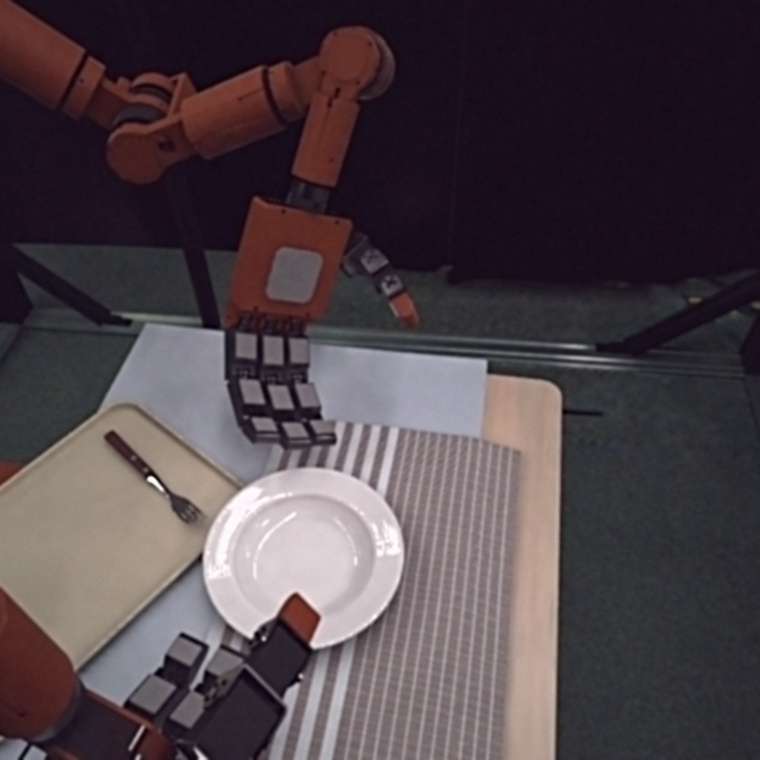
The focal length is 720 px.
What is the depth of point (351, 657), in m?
0.72
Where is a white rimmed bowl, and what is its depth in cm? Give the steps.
Location: (360, 571)
Edge pixels: (205, 541), (401, 571)
Size in the image = √((401 - 205)² + (571 - 541)²) = 198 px
Real size ≈ 21.2 cm
Depth = focal length · real size / size in the image = 720 · 21.2 / 198 = 77.1 cm
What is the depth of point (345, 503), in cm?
80.8
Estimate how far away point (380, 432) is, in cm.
90.6
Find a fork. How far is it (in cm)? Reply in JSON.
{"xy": [115, 438], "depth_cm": 92.8}
